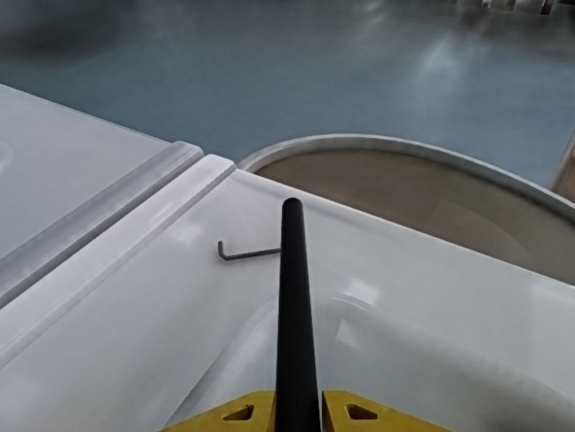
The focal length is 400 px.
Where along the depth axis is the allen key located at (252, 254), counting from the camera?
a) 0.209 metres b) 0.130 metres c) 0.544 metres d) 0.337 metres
a
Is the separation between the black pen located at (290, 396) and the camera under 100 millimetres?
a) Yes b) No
a
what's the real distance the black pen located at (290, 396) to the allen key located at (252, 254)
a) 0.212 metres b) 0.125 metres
b
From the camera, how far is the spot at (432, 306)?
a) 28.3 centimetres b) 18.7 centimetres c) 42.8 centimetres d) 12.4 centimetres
b
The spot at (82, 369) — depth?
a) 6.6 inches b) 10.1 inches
a
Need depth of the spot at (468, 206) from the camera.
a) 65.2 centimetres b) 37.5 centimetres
a
